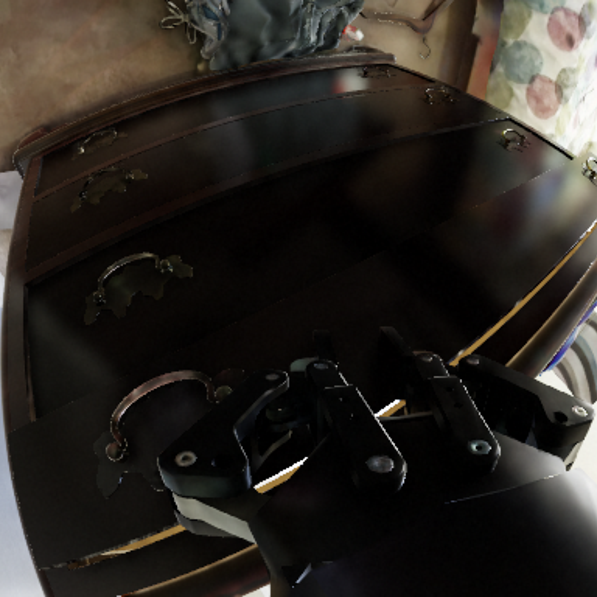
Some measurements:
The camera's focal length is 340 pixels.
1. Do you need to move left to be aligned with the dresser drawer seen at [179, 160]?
Yes.
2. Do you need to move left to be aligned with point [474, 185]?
No.
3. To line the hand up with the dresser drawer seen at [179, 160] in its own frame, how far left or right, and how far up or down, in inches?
left 6.3 and up 4.9
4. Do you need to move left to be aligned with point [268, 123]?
Yes.
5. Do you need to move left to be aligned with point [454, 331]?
No.
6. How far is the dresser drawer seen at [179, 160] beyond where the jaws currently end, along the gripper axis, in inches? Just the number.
9.7
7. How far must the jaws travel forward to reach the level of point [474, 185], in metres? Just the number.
0.199
